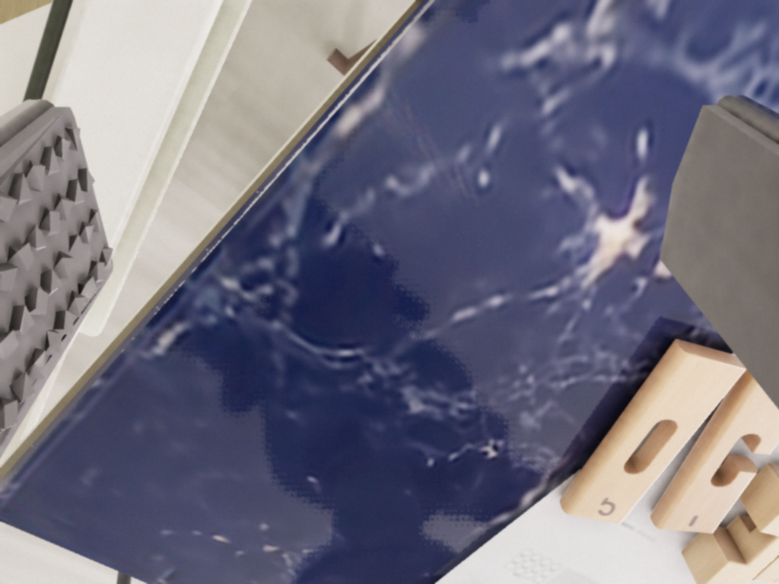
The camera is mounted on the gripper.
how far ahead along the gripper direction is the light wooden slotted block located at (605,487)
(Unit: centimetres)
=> approx. 8.5 cm
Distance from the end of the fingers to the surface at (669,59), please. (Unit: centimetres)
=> approx. 12.9 cm
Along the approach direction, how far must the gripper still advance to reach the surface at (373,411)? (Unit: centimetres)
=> approx. 9.7 cm
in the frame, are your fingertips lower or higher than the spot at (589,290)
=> higher
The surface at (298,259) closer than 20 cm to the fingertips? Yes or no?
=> yes
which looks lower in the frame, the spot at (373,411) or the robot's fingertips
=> the spot at (373,411)
